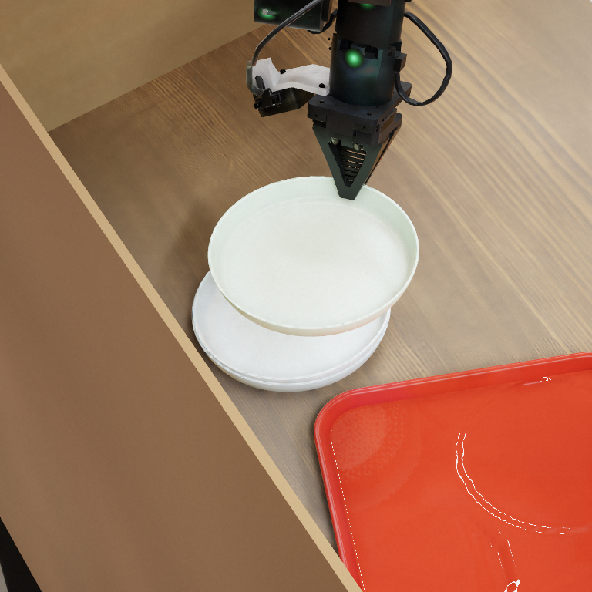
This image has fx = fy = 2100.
Question: Where along the depth axis is point (x=3, y=270), counting from the camera?
Answer: 1.30 m from the camera.

Question: Work out how much farther the white plate @ (x=300, y=388) lies from the camera than point (x=134, y=533) does.
Answer: 0.63 m, approximately.

Question: How far into the scene is point (x=584, y=557), counting from the camera?
Answer: About 1.76 m.

Question: How far back from the lens is point (x=274, y=449)?
Answer: Its depth is about 1.86 m.

Question: What is the depth value of point (x=327, y=35)?
Answer: It's 2.23 m away.

Question: does the camera sit more than 1.3 m from point (x=234, y=19)
Answer: yes

Question: How far away does point (x=219, y=1) sit from the point where this was shot?
Answer: I'd estimate 2.19 m.

Question: Now find how far the white plate @ (x=300, y=388) is from point (x=274, y=449).
Answer: Somewhere around 0.06 m.

